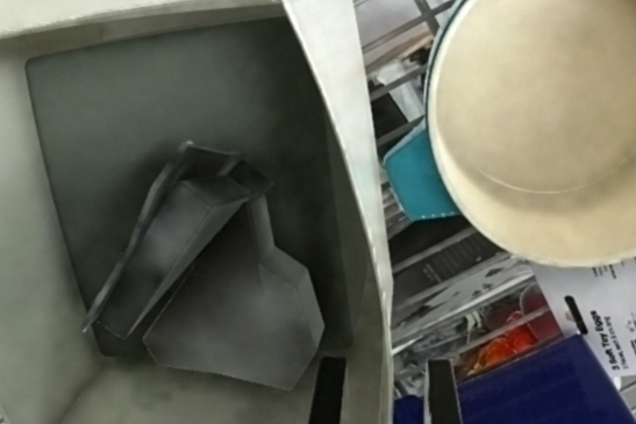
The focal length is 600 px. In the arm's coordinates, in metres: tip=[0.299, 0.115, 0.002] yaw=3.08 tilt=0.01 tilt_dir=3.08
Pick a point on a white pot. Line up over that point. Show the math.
White pot: at (534, 112)
Going straight down, the gripper lands at: (385, 360)
Offset right in the image ≈ 0.067 m
Offset up in the image ≈ 0.047 m
Image right, in the arm's axes = (cos(yaw), sin(yaw)) = (cos(3.08), sin(3.08)) = (-0.998, 0.062)
Image up, in the arm's axes = (-sin(yaw), cos(yaw)) = (-0.062, -0.998)
Move = offset right × image right + offset up × image up = 0.067 × (-0.998, 0.062) + 0.047 × (-0.062, -0.998) = (-0.070, -0.043) m
Goal = tip + move = (0.299, 0.115) + (-0.070, -0.043) = (0.229, 0.072) m
Distance to move = √((-0.070)² + (-0.043)²) = 0.082 m
Lined up before moving (within 0.02 m)? 0.082 ≥ 0.02, so no
